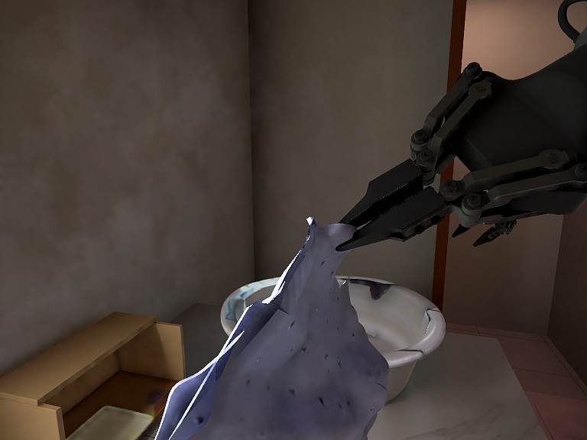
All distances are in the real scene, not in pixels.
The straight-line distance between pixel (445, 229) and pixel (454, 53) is 0.7 m.
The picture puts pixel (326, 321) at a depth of 0.2 m.
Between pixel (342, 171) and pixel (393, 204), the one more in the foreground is pixel (393, 204).
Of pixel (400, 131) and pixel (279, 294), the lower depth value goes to pixel (279, 294).
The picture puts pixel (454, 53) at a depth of 1.5 m.
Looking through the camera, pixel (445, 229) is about 1.6 m away.
